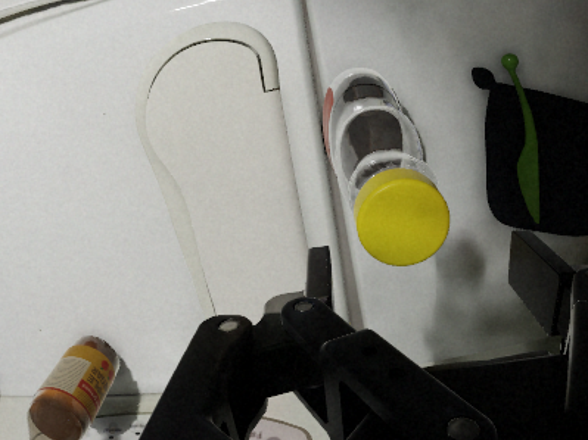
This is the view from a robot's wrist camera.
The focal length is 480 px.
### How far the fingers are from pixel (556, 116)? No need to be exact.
The distance from the fingertips to pixel (556, 116) is 13 in.

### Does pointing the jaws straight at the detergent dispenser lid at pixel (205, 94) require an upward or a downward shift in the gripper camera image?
In image space, the end effector points at the detergent dispenser lid at pixel (205, 94) after moving up.

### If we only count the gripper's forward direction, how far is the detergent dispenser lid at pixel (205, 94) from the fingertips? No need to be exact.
In the gripper's forward direction, the gap from the tips to the detergent dispenser lid at pixel (205, 94) measures 10 in.

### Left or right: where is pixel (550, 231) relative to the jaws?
For alignment with pixel (550, 231), the direction of travel is right.

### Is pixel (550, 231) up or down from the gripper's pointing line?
For pointing at pixel (550, 231), the required vertical shift in the tool frame is down.

